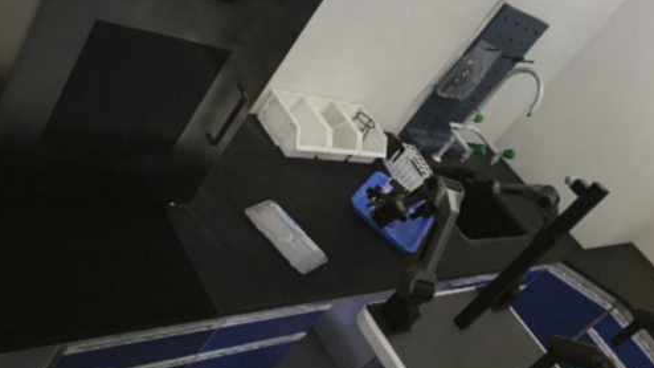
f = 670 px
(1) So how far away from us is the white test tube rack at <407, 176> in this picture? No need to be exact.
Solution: 256 cm.
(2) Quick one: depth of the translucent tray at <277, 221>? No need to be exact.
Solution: 194 cm.
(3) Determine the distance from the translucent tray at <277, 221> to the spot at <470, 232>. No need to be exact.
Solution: 148 cm.
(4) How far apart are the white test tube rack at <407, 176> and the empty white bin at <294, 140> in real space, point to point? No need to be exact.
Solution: 55 cm.
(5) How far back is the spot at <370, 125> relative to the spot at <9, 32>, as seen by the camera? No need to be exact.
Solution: 142 cm.
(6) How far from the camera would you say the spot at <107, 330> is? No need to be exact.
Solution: 134 cm.
